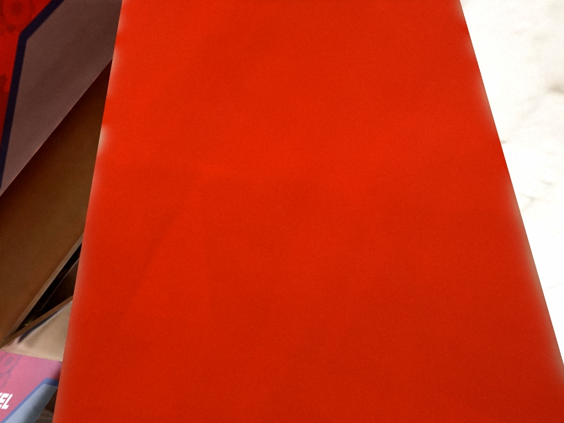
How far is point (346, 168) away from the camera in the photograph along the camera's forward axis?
0.065m

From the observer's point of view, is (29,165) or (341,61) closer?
(341,61)

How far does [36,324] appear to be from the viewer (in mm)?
186

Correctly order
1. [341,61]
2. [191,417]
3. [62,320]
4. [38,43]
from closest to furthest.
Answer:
[191,417] → [341,61] → [38,43] → [62,320]

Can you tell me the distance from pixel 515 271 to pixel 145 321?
46 millimetres

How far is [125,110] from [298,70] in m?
0.028

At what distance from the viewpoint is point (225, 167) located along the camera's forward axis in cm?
6.6

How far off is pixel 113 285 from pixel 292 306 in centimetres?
2.4

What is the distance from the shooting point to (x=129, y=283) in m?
0.060

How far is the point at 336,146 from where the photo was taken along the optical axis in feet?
0.218

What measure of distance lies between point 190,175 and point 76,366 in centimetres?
2.9

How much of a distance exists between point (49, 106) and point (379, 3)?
164 millimetres

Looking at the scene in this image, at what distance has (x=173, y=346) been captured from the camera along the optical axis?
5.6 centimetres

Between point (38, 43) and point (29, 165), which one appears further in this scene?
point (29, 165)

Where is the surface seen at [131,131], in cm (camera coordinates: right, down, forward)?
(-2.3, -1.2, 7.0)

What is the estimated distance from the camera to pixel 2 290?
0.186 m

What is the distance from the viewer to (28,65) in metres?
0.174

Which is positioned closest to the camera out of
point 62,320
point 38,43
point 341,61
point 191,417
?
point 191,417

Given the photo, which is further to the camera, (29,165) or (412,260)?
(29,165)

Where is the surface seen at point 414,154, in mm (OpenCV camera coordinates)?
(19, -8, 65)

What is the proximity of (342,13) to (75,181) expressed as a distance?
0.169 meters

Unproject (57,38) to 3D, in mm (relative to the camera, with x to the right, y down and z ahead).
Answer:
(-90, -69, 182)

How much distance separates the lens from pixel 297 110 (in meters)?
0.070
